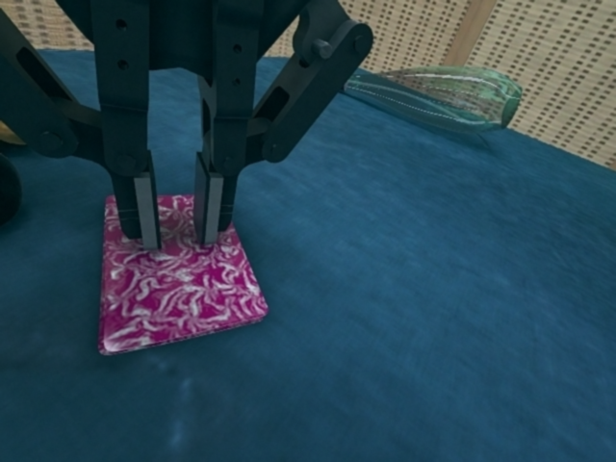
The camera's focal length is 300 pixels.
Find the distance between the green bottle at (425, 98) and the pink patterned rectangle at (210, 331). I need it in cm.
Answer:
44.1 cm
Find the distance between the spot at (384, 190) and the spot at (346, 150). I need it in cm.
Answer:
7.0 cm
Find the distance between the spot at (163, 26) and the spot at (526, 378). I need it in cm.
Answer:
19.4 cm
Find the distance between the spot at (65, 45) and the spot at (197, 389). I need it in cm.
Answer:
70.6 cm
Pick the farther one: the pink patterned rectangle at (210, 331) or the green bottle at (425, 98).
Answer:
The green bottle
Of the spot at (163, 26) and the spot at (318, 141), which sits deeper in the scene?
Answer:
The spot at (318, 141)
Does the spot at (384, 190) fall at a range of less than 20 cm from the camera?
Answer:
Nope
